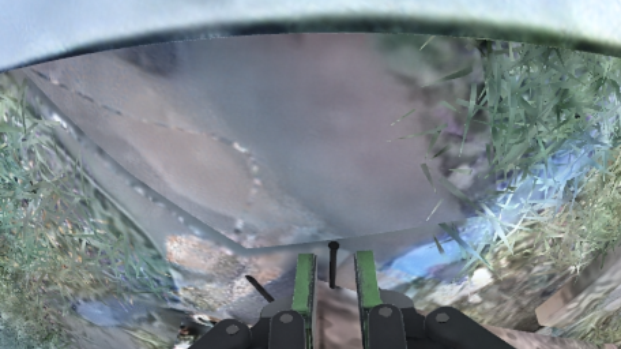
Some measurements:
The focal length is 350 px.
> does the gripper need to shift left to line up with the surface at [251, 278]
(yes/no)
Yes
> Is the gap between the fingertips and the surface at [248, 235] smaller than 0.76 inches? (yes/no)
No
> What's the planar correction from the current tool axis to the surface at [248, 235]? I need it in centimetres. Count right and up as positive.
-4.0, 1.8
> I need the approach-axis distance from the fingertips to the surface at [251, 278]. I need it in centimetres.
1.7
